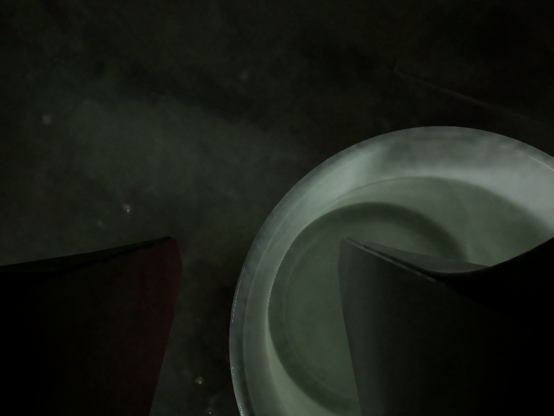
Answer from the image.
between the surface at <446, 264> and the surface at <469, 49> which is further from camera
the surface at <469, 49>
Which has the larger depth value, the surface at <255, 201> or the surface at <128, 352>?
the surface at <255, 201>
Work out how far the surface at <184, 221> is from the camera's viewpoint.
20.1 cm
